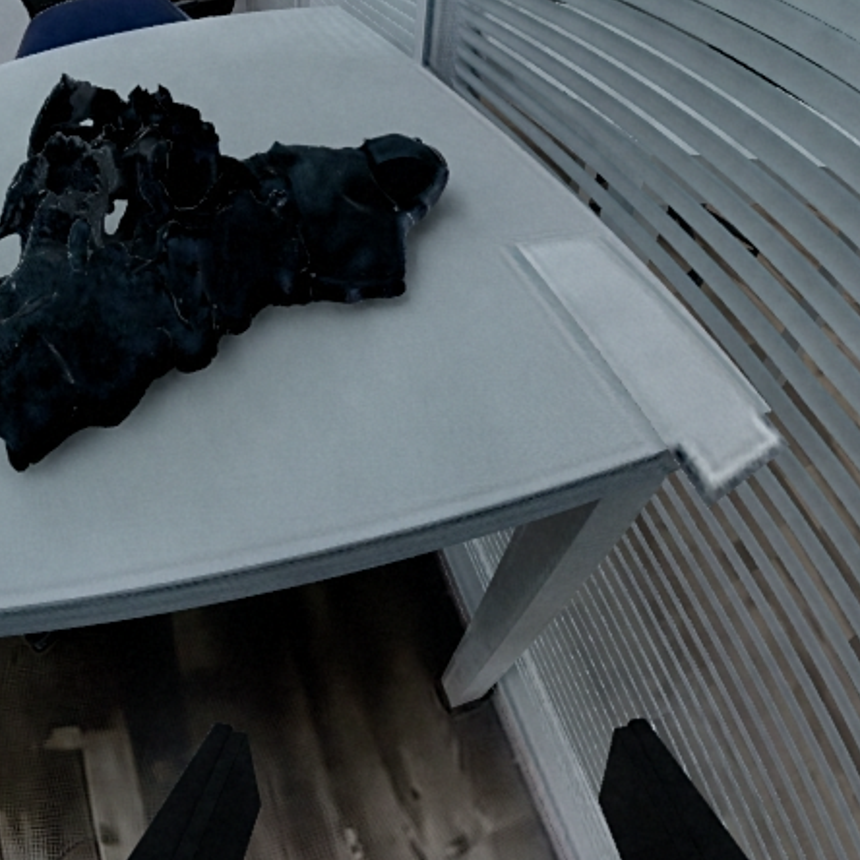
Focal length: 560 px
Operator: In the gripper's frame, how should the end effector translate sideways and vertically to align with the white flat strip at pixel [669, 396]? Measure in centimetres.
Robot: Shift 11.9 cm to the right and 6.2 cm up.
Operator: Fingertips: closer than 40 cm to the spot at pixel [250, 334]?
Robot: yes
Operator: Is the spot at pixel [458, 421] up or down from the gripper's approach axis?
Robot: For pointing at the spot at pixel [458, 421], the required vertical shift in the gripper's own frame is up.
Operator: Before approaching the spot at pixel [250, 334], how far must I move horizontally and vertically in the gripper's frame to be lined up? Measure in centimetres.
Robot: The alignment correction needed for the spot at pixel [250, 334] in the end effector's frame is 8.2 cm to the left and 9.1 cm up.
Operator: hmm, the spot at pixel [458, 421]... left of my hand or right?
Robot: Right, I think.
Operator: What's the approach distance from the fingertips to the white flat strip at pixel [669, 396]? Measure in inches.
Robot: Still 6.4 in.
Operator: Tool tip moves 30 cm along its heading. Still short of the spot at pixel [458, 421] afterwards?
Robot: no
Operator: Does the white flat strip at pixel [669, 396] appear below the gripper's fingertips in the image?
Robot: No.
